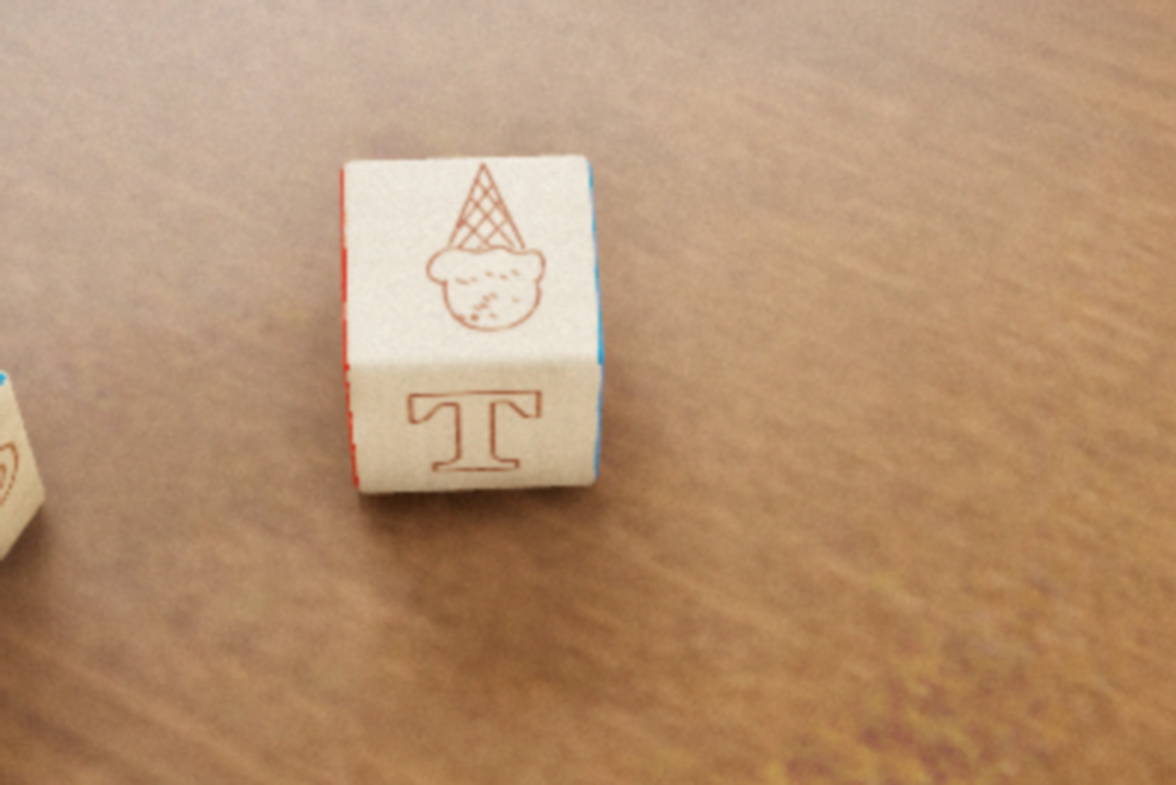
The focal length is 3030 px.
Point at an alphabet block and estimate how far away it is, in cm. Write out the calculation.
Position in the image: (445, 389)
Edge pixels: (468, 157), (477, 488)
Size in pixels = √((477 − 468)² + (488 − 157)²) = 331 px
Physical size ≈ 4.1 cm
Depth = focal length × physical size ÷ size in pixels = 3030 × 4.1 ÷ 331 = 37.5 cm
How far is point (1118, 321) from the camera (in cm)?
39.6
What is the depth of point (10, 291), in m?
0.386
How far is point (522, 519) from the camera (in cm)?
37.5
